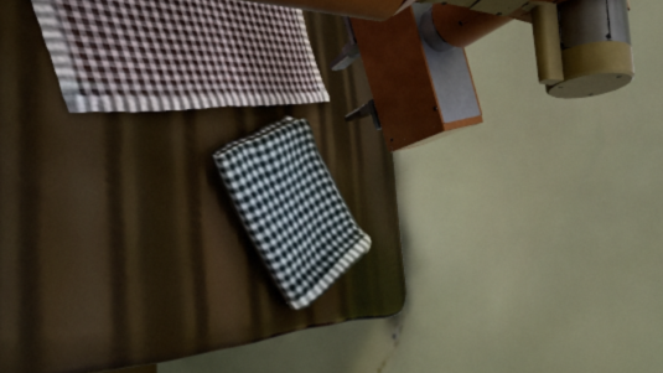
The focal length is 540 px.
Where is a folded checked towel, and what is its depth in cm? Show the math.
Location: (293, 174)
Opposite edges: (252, 130), (333, 283)
Size in the image = √((333 - 252)² + (283 - 130)²) = 173 px
Real size ≈ 16.4 cm
Depth = focal length · real size / size in the image = 540 · 16.4 / 173 = 51.2 cm
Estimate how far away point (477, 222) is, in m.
0.688
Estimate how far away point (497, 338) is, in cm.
66.0
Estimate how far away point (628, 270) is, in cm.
58.5
